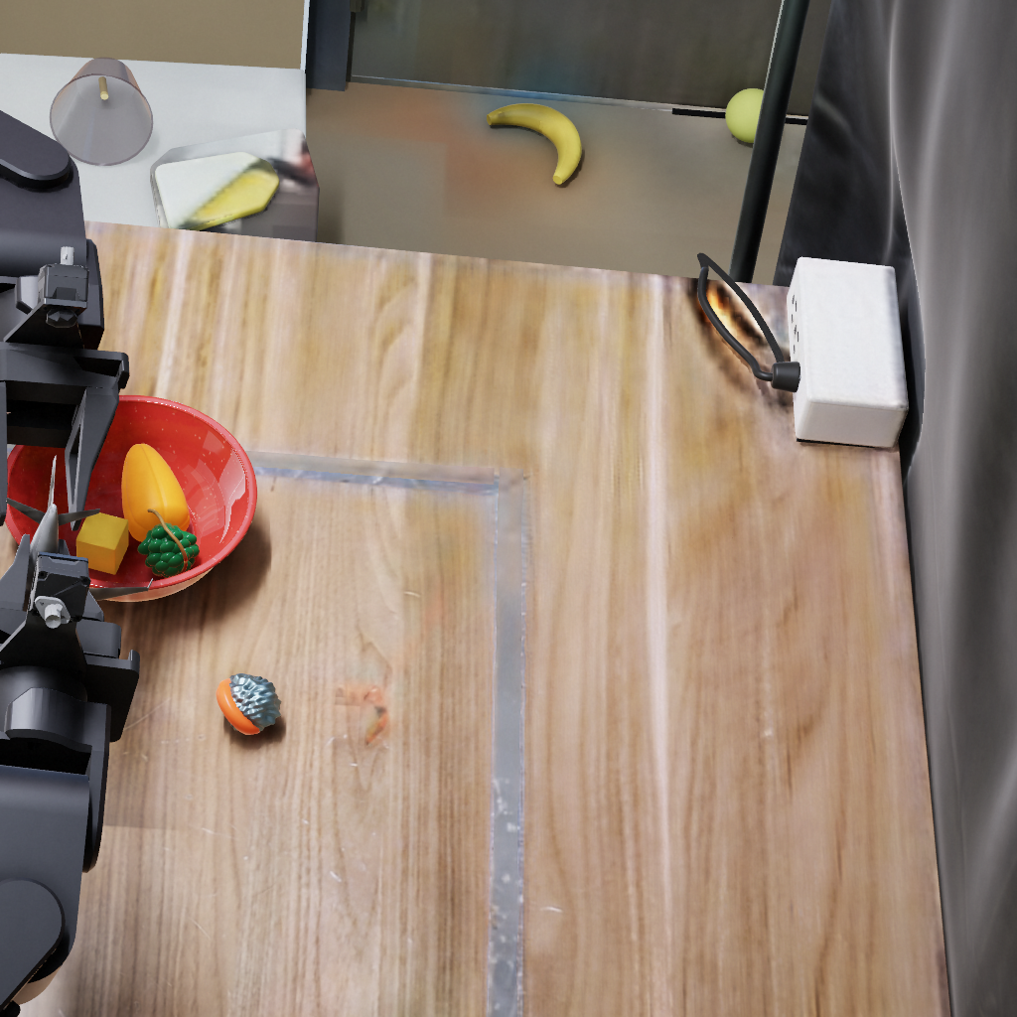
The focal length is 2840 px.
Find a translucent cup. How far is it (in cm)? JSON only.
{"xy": [93, 121], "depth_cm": 292.0}
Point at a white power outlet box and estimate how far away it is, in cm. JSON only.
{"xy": [864, 376], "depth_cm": 196.6}
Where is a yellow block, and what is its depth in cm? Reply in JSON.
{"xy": [107, 547], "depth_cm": 182.0}
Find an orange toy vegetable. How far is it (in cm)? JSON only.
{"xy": [158, 505], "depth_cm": 182.9}
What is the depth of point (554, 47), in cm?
343.2
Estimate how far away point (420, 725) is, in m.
1.794
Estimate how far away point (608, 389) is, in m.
1.997
